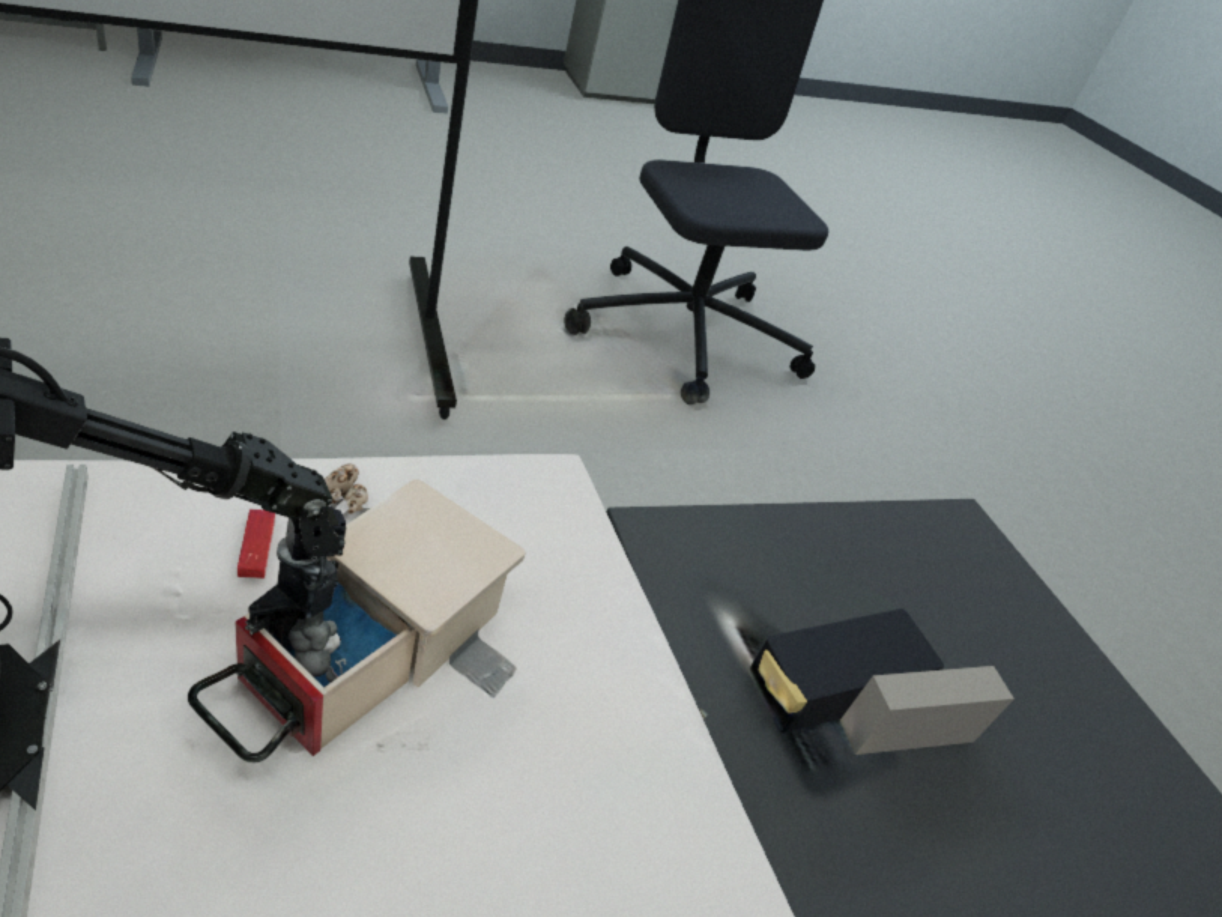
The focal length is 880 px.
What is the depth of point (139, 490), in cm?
102.4
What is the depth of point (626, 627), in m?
0.99
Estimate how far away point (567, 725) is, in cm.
87.8
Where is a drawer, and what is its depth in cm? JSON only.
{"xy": [277, 684], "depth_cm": 79.1}
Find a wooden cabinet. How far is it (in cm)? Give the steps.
Pixel: (442, 575)
Edge pixels: (367, 511), (480, 629)
Span in the image = √((480 − 367)² + (629 − 511)²) = 163 px
True span ≈ 17.5 cm
Distance from the camera = focal length × true span / span in the image = 880 × 17.5 / 163 = 94.5 cm
